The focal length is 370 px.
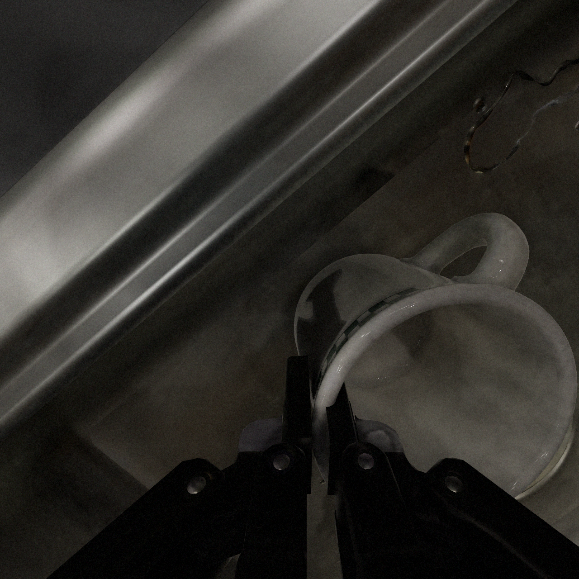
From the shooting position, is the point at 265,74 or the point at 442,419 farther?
the point at 442,419

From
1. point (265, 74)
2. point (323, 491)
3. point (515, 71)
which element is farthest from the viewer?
point (323, 491)

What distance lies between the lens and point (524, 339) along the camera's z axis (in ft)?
0.389

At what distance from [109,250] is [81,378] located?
166 mm

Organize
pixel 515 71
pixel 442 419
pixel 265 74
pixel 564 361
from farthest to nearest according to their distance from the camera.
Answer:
pixel 515 71
pixel 442 419
pixel 564 361
pixel 265 74

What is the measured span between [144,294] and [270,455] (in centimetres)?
4.7

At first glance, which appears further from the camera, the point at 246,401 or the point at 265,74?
the point at 246,401

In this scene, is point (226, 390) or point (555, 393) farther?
point (226, 390)

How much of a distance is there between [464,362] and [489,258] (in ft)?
0.189

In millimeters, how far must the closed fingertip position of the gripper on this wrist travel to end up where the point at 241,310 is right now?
95

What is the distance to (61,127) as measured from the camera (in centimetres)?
7.1

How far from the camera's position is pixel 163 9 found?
6.7 centimetres

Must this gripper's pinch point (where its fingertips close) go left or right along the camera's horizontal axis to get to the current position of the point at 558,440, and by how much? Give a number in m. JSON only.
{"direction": "right", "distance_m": 0.079}

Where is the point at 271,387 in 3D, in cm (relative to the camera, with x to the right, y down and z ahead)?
(-1.1, 6.2, 23.4)

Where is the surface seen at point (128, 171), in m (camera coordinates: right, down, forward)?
(-0.031, -0.022, 0.070)

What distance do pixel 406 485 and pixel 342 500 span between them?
0.016 metres

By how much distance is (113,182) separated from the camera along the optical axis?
0.071 meters

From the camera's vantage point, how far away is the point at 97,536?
71 mm

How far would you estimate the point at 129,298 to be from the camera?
0.262 feet

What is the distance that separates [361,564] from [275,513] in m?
0.018

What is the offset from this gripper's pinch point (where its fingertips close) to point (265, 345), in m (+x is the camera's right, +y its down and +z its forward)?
(-0.022, 0.003, 0.094)

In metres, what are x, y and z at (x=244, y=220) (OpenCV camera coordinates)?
(-0.009, -0.015, 0.079)

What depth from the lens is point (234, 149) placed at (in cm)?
7.2

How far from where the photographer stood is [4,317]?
0.246 ft

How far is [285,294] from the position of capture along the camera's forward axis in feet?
0.714

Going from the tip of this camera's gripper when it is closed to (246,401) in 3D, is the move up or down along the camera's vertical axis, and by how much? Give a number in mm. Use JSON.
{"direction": "down", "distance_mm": 40}

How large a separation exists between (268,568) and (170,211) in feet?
0.218
